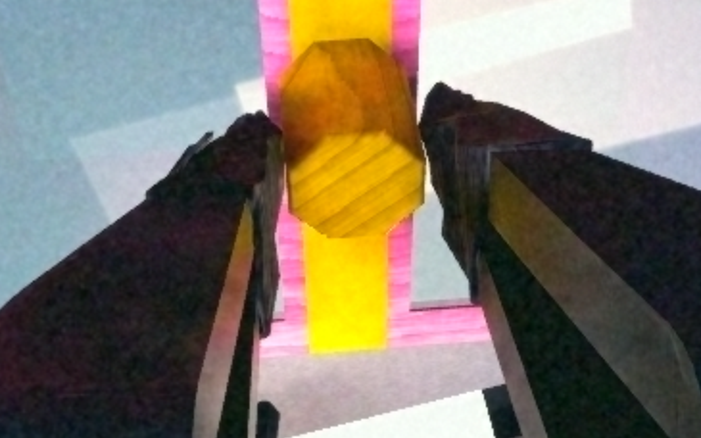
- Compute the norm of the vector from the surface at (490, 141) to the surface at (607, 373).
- About 3.0 centimeters
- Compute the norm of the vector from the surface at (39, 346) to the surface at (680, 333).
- About 5.0 centimeters
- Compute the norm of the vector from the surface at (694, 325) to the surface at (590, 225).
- About 2.1 centimeters
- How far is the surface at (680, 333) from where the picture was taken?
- About 7.7 centimeters
